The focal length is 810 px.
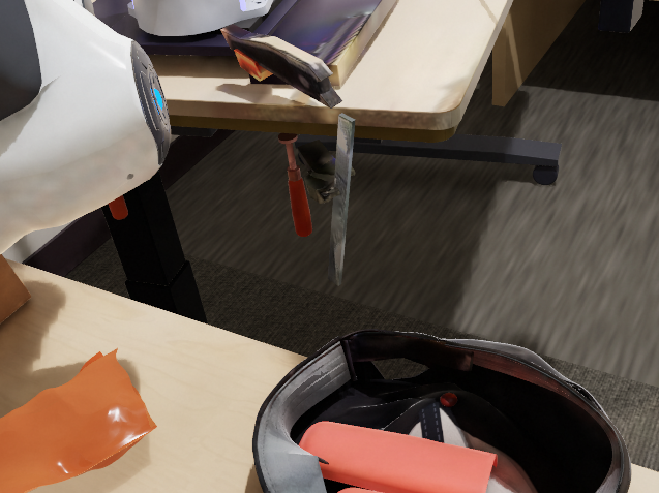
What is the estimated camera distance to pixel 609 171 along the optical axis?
2051 mm

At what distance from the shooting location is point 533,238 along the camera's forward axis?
1874 millimetres

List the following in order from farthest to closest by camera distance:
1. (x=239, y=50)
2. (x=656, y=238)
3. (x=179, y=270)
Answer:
(x=656, y=238) > (x=179, y=270) > (x=239, y=50)

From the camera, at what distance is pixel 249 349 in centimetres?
58.2

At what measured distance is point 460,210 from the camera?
78.59 inches

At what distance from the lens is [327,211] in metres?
2.06

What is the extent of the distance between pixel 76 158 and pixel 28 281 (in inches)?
11.19

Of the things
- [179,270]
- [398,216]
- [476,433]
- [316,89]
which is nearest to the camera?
[476,433]

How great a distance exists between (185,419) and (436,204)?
1.55 meters

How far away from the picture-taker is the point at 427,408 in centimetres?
48.3

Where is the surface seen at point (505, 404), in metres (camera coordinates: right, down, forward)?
(0.110, 0.099, 0.505)

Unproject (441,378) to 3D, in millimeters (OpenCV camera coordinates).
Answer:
(73, 86, 524)

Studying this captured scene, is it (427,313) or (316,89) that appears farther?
(427,313)

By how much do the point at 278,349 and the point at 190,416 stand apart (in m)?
0.08

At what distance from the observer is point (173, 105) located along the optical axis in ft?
2.98

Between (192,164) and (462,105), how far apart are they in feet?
5.24

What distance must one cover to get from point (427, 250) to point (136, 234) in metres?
0.90

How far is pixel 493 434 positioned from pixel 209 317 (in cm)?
136.2

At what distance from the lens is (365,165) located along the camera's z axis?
2214mm

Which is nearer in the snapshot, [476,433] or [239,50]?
[476,433]

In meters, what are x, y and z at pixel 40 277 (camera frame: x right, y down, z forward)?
(-0.248, 0.027, 0.684)

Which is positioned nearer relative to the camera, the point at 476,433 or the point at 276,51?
the point at 476,433

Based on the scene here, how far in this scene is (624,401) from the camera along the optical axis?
146.7cm
